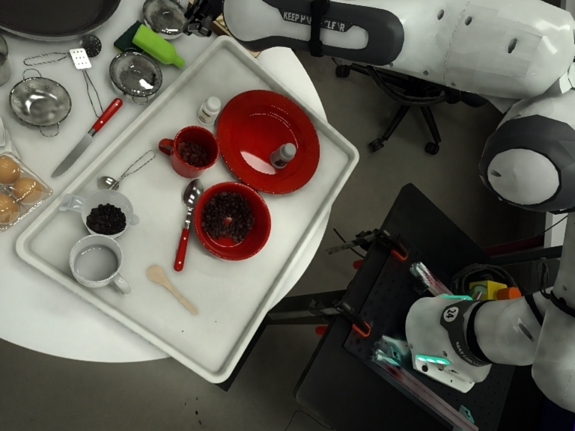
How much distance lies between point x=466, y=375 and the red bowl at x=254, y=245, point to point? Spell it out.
five hundred nine millimetres

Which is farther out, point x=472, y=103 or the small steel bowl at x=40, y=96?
point x=472, y=103

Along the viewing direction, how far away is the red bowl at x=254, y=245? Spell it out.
eight hundred fifty millimetres

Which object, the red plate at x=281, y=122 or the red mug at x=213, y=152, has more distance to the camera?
the red plate

